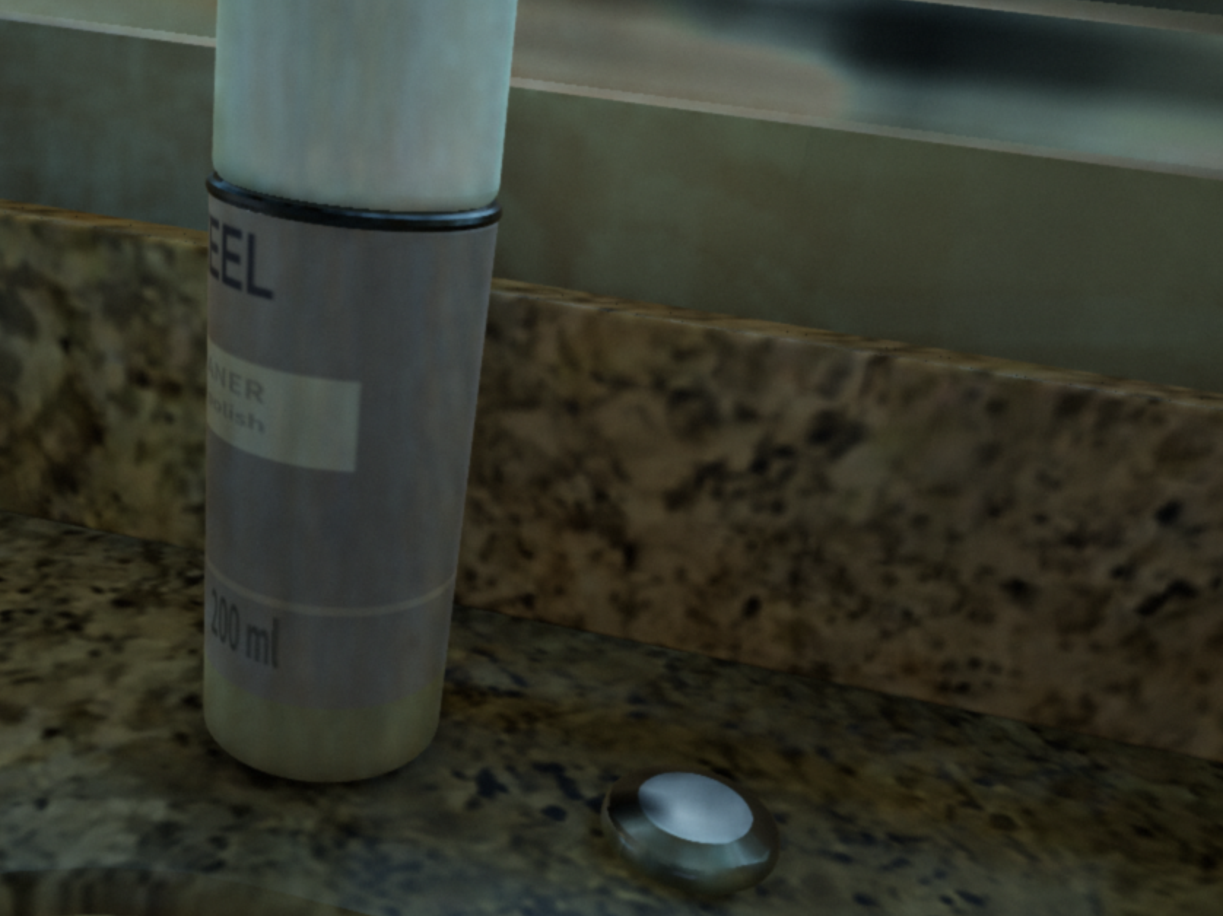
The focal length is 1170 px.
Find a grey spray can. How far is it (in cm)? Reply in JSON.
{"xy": [399, 187], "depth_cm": 21.7}
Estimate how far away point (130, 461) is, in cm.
36.8
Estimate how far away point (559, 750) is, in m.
0.300
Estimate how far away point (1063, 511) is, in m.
0.308
